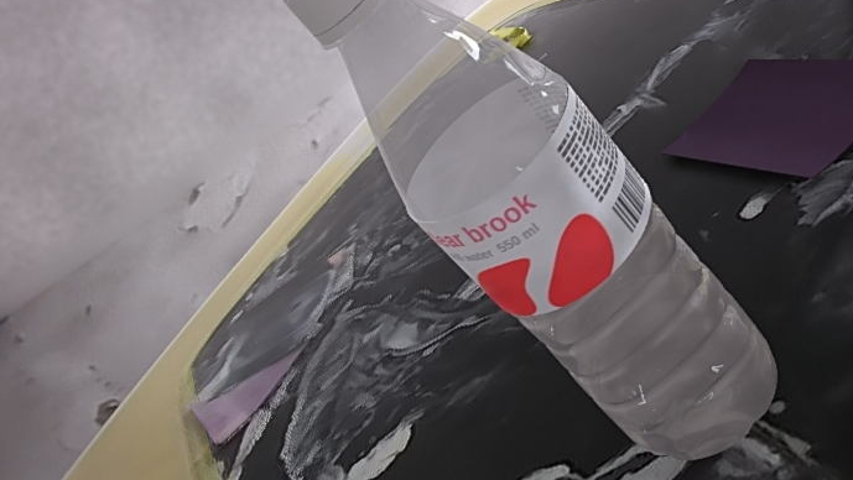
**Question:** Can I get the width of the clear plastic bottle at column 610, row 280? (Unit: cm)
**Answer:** Approximately 6.2 cm.

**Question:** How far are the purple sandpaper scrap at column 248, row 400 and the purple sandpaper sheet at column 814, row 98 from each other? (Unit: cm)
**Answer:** I get 44.1 cm.

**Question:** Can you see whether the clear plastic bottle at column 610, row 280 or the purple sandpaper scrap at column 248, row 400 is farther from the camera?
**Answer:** The purple sandpaper scrap is the farther one.

